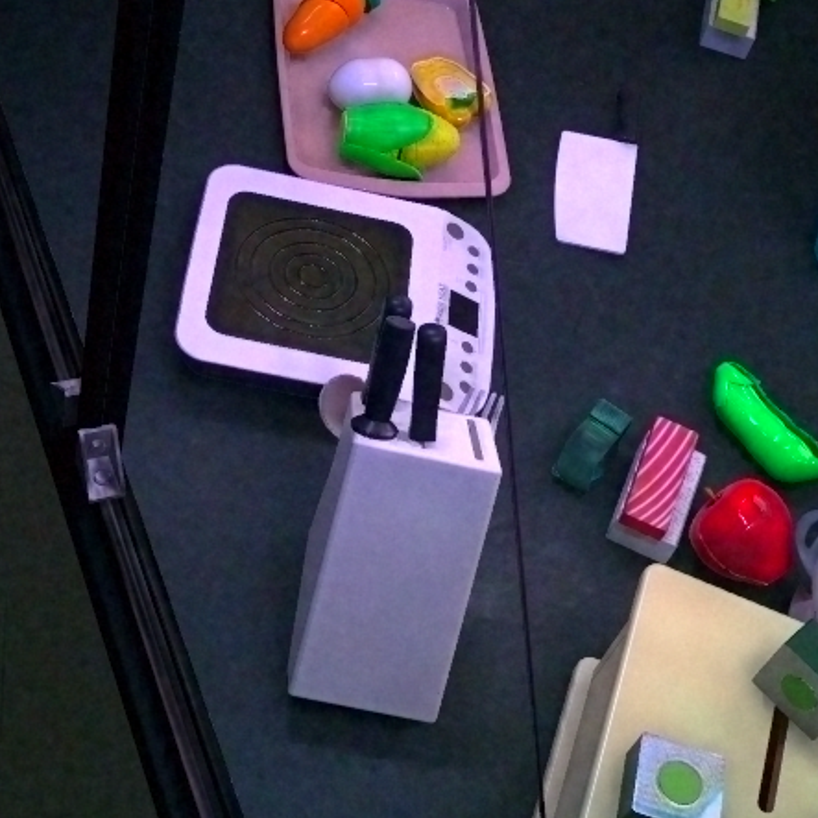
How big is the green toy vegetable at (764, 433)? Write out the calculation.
Actual span ≈ 8.1 cm
Edge pixels: (714, 377), (807, 480)
Span in the image = √((807 − 714)² + (480 − 377)²) = 139 px
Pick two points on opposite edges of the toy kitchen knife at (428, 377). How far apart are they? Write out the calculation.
Actual span ≈ 5.9 cm
Edge pixels: (422, 448), (433, 323)
Span in the image = √((433 − 422)² + (448 − 323)²) = 125 px
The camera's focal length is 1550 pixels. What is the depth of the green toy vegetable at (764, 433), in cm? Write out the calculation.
Distance from the camera = focal length × actual span ÷ span in the image = 1550 × 8.1 ÷ 139 = 90.3 cm
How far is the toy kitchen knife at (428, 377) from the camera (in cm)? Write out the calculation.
Distance from the camera = focal length × actual span ÷ span in the image = 1550 × 5.9 ÷ 125 = 73.2 cm
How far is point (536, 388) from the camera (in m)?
0.923
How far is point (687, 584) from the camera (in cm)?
72.2
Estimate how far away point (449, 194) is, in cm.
99.0
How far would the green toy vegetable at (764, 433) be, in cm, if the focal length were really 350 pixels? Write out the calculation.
Distance from the camera = focal length × actual span ÷ span in the image = 350 × 8.1 ÷ 139 = 20.4 cm
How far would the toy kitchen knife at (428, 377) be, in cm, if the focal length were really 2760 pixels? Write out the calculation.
Distance from the camera = focal length × actual span ÷ span in the image = 2760 × 5.9 ÷ 125 = 130.3 cm
